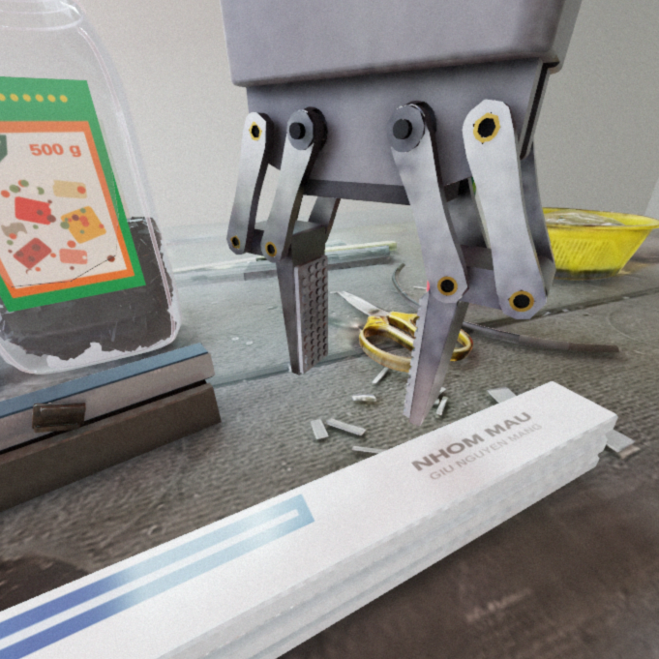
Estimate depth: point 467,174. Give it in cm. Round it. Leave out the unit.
9
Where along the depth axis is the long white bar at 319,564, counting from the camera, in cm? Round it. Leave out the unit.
10
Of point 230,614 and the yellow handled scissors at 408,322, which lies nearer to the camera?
point 230,614
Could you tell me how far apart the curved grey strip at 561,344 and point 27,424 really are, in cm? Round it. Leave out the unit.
37
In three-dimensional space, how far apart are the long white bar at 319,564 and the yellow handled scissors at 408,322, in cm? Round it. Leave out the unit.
26
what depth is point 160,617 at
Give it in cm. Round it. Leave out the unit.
9
